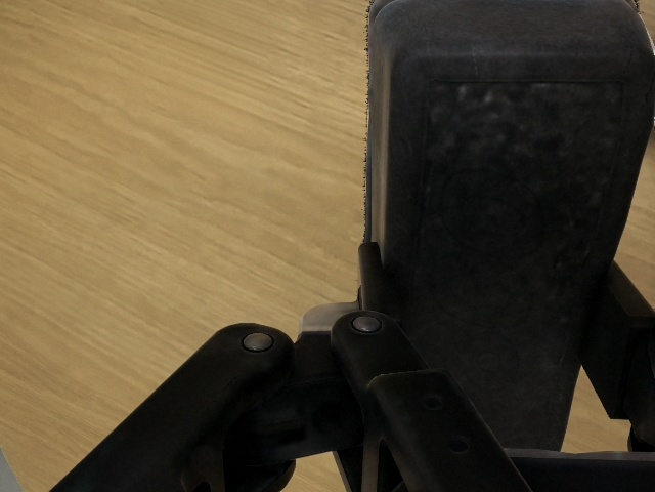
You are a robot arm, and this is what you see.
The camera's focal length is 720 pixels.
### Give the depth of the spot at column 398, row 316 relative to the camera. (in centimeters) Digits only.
13.1

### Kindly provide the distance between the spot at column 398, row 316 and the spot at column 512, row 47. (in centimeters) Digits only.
5.0

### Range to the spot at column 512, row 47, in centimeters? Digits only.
12.1

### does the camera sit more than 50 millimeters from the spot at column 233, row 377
yes

